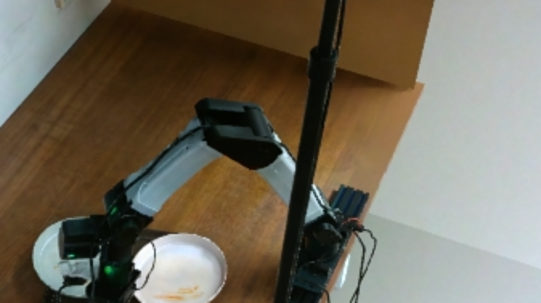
Tell me how far into the scene point <8, 79> sits, measured from the camera.
197cm
Give me the direct distance from point <10, 0> to point <203, 29>.
53cm
Report the depth value at point <241, 61>.
218cm
Distance of point <10, 0> from the lens?
188cm
